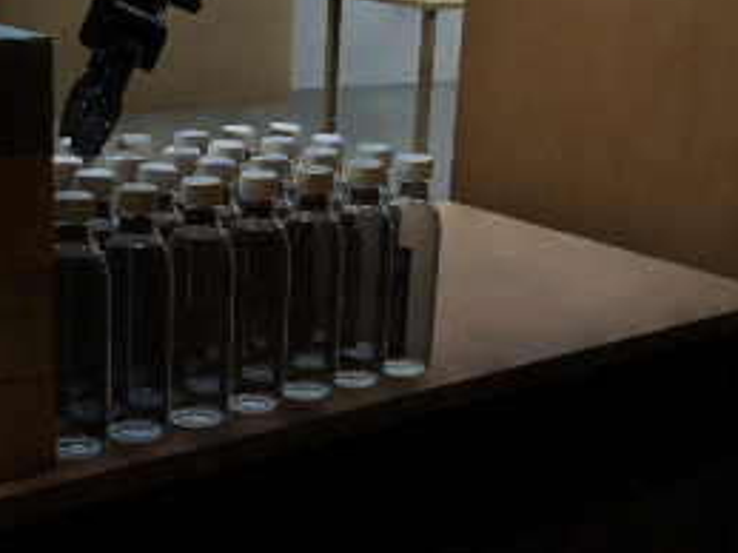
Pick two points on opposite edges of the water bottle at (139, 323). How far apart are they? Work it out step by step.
True span: about 20.6 cm
Edge pixels: (135, 182), (143, 441)
Apparent span = sqrt((143 - 135)^2 + (441 - 182)^2) = 259 px
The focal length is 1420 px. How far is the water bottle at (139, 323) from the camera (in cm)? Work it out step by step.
Depth = focal length * true span / apparent span = 1420 * 20.6 / 259 = 112.9 cm
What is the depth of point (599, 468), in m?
1.624
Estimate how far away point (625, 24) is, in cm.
181.9
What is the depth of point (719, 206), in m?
1.758
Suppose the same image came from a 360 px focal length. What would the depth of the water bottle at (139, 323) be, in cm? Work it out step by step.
Depth = focal length * true span / apparent span = 360 * 20.6 / 259 = 28.6 cm
